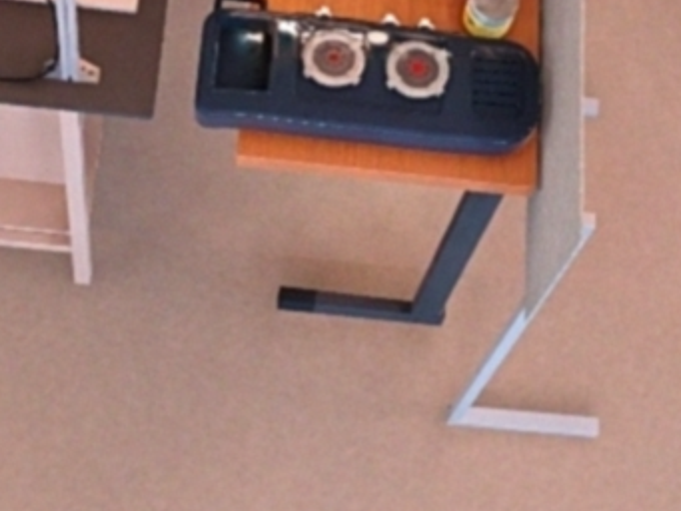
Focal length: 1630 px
the dark toy stove at (420, 68) distance from lens:
2.14m.
distance from camera to the point at (626, 194):
2.96m.
direct distance the dark toy stove at (420, 68)–the point at (100, 184):
0.89m.
the point at (100, 184) z-depth:
2.85m.
